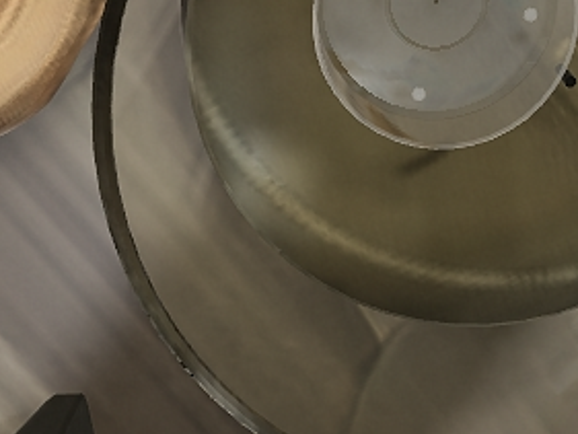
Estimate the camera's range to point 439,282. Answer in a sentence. Point 439,282 has a depth from the camera of 0.194 meters.
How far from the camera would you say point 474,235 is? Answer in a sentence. Point 474,235 sits 0.191 meters from the camera.
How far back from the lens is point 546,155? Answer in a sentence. The photo places point 546,155 at a depth of 0.186 meters.
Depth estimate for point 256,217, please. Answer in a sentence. The camera depth at point 256,217 is 0.190 meters.
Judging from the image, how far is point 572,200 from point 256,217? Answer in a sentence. The estimated distance from point 256,217 to point 572,200 is 0.051 meters.
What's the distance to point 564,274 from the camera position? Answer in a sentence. The estimated depth of point 564,274 from the camera is 0.193 meters.
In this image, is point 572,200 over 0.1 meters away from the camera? yes
